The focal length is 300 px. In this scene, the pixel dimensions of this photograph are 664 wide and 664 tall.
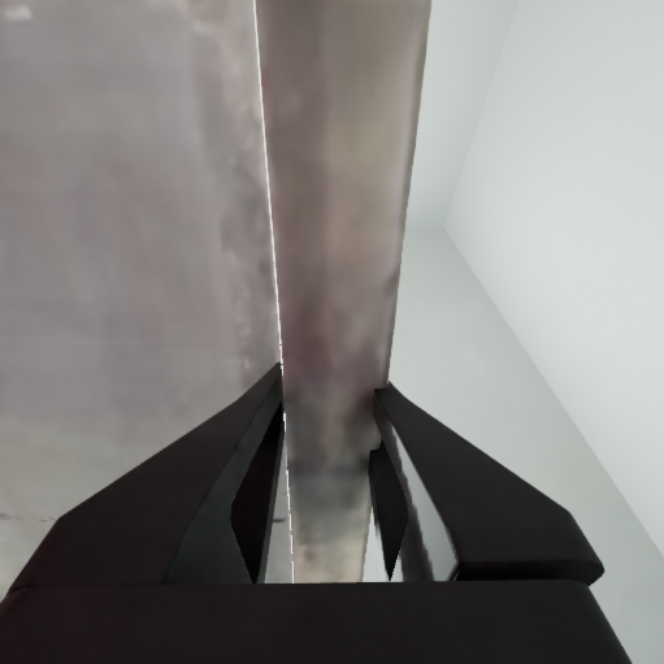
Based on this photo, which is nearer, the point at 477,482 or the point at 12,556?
the point at 477,482

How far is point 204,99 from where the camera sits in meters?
0.09

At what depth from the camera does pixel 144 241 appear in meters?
0.10

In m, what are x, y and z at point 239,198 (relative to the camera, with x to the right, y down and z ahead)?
(-0.030, -0.044, 0.099)

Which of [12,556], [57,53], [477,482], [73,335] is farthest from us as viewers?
[12,556]

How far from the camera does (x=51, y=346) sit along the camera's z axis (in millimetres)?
123

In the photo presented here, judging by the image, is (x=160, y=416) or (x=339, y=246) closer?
(x=339, y=246)

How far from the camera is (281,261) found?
0.223 feet

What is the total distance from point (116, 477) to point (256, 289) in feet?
0.43

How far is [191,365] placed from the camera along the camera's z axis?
0.13 metres

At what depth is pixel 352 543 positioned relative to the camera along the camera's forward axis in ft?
0.39

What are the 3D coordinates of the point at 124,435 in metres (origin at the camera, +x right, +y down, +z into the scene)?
(-0.099, 0.049, 0.145)

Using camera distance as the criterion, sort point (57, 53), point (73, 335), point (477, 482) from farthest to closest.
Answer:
point (73, 335) → point (57, 53) → point (477, 482)

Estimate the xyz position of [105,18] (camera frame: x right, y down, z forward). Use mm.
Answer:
(-59, -81, 79)

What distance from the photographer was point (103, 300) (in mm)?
114

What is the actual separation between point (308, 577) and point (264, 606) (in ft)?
0.39

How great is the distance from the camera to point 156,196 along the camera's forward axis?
0.322 feet

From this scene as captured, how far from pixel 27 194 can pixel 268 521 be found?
0.13 m

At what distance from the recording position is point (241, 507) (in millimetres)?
87

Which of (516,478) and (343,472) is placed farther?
(343,472)

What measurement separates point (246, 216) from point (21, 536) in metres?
0.23

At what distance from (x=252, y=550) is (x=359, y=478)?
1.50 inches

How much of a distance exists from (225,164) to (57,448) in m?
0.16
